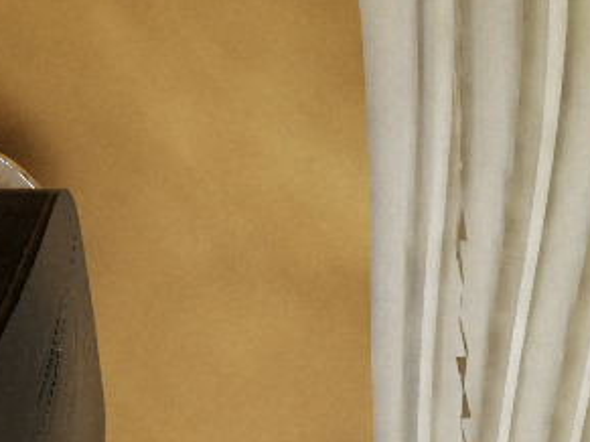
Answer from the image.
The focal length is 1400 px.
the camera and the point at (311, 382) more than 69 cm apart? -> No.
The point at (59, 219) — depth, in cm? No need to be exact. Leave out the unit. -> 9
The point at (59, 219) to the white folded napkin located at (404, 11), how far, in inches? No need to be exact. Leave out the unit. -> 1
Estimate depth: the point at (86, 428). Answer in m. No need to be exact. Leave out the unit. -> 0.09
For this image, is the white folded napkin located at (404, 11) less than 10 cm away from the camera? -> Yes.
